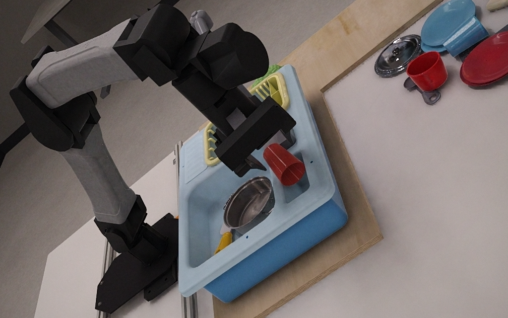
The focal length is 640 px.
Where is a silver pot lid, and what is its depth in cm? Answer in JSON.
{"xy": [400, 48], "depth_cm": 110.2}
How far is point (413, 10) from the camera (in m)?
1.153
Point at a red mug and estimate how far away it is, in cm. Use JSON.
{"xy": [434, 76], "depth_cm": 95.6}
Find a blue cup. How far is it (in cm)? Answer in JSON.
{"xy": [471, 28], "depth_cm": 95.9}
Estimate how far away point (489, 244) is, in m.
0.729
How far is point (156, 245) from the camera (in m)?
1.163
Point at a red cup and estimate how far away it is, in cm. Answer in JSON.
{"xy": [279, 164], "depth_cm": 90.1}
